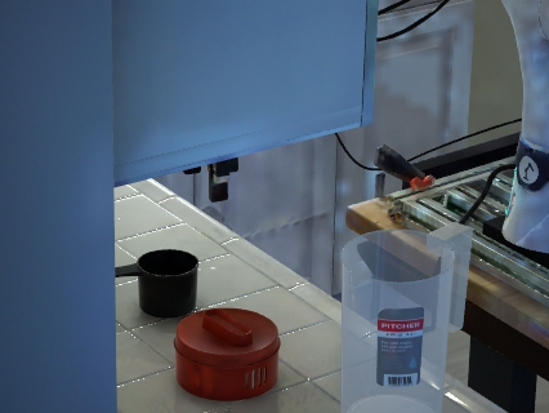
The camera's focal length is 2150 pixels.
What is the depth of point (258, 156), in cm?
422.6
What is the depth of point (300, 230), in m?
4.366
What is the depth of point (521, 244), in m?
2.917
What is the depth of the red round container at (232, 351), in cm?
246.3
